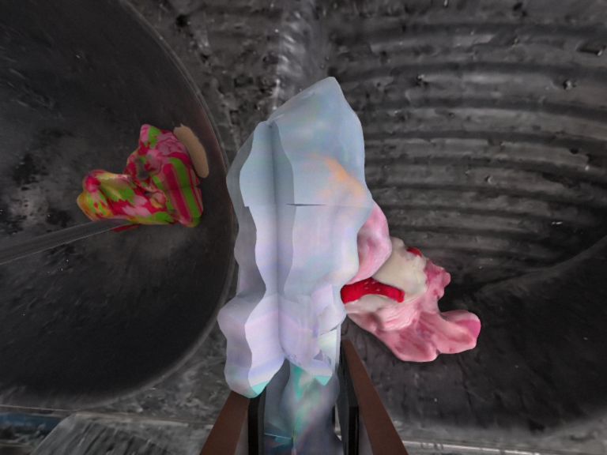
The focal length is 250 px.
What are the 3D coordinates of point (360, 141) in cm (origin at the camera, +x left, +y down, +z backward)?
(-2.1, -3.1, -9.0)

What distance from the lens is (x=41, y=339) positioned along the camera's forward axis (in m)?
0.333

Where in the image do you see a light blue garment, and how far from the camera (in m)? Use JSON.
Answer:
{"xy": [300, 181], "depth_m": 0.066}

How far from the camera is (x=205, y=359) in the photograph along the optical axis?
25.4 centimetres

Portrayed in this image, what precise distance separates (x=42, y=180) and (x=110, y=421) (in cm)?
36.8

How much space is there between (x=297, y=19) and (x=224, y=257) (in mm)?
261

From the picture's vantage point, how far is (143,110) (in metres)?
0.364

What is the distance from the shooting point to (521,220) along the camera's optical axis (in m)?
0.300

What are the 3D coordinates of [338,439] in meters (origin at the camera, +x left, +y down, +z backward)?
(-0.013, 0.076, -0.089)

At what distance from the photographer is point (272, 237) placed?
0.236 feet

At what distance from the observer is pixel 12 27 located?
0.270 metres

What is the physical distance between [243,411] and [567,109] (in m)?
0.342

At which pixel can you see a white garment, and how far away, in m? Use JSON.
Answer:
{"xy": [409, 261], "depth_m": 0.293}

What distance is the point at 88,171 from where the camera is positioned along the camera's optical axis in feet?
1.351

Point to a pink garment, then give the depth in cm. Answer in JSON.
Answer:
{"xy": [401, 333], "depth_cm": 34.3}

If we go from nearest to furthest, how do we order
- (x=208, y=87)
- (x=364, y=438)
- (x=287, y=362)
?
(x=364, y=438), (x=287, y=362), (x=208, y=87)

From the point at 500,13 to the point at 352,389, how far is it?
28.6 centimetres

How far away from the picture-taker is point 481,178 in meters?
0.267

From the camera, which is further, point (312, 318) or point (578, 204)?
point (578, 204)
